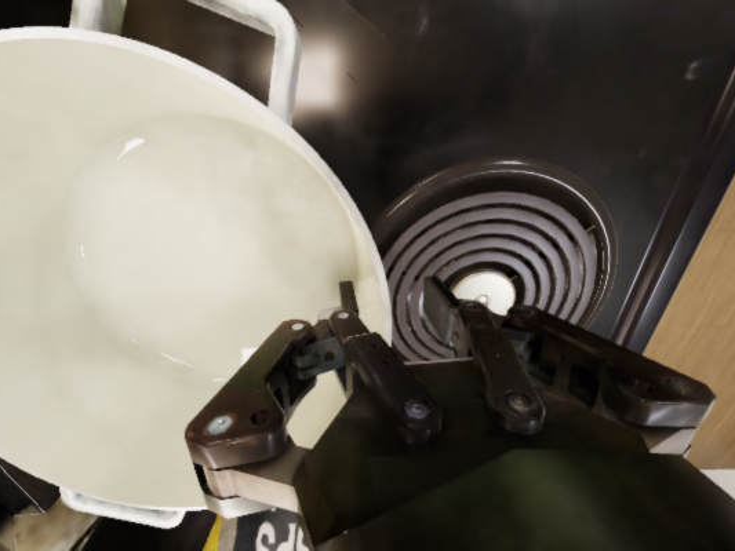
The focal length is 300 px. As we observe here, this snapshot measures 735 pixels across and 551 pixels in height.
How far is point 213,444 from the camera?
68 mm

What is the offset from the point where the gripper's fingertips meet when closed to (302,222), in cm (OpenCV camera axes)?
(-6.1, -5.1, 5.3)

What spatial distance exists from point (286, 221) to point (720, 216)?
1.721 metres

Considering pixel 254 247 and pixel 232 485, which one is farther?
pixel 254 247

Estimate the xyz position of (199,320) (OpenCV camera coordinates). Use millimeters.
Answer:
(-146, 38, 249)

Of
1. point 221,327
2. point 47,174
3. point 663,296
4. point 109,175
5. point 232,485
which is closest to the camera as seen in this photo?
point 232,485

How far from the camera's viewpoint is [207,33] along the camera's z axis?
0.592ft

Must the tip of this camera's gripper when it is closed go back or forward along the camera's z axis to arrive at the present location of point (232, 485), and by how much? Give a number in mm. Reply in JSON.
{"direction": "back", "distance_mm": 101}

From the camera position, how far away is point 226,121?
0.192 metres

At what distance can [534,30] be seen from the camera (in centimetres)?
19.2

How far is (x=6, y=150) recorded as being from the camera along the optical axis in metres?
0.144

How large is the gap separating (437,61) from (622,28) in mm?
110

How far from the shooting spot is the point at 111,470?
0.185 meters

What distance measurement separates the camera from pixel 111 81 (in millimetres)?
132

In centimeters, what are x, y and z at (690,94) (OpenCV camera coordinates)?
(20.8, -11.8, 21.3)

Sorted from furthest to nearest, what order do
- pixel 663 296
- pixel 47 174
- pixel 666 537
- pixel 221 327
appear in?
1. pixel 663 296
2. pixel 221 327
3. pixel 47 174
4. pixel 666 537

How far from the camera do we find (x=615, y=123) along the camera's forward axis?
0.219 metres

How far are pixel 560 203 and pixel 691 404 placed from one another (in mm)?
198

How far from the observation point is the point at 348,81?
197mm

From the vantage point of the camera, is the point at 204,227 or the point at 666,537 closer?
the point at 666,537

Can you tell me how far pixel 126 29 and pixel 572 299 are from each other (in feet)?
1.230

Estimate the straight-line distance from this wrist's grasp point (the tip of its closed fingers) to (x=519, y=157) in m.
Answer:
0.144

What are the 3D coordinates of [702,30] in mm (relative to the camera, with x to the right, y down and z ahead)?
(200, -148, 197)

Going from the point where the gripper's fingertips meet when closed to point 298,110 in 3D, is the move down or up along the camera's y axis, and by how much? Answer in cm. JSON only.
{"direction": "up", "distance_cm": 12.2}

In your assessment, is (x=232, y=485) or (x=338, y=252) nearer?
(x=232, y=485)

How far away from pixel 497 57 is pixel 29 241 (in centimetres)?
32.3

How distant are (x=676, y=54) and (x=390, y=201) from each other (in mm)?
194
